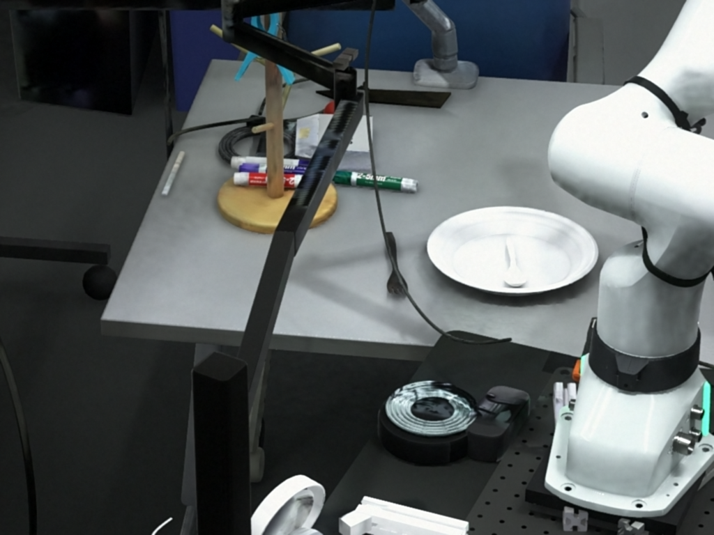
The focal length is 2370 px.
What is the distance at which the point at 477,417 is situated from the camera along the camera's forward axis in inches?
106.83

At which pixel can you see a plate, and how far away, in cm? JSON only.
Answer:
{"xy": [483, 257], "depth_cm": 319.4}

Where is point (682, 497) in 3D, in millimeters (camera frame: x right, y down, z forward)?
(353, 249, 2570)

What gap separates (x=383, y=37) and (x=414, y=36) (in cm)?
5.3

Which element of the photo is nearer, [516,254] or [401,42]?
[516,254]

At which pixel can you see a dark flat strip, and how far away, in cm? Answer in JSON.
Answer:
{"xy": [379, 97], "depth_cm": 358.8}

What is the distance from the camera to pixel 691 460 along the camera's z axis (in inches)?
102.79

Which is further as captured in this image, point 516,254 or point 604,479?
point 516,254

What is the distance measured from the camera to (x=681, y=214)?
7.963ft

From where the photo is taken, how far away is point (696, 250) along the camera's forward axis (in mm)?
2450

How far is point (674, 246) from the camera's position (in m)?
2.453

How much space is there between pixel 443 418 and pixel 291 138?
85.0 cm

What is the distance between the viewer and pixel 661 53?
2494 millimetres

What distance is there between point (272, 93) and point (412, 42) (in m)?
0.898

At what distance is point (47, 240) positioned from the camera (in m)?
4.466

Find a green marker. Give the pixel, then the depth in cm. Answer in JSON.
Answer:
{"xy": [388, 181], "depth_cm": 334.4}

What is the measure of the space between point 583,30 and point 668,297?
1.519m

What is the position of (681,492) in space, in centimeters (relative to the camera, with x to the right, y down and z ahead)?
(35.2, 24.4, 256.8)

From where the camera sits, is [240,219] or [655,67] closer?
[655,67]

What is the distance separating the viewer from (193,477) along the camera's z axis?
11.856 feet
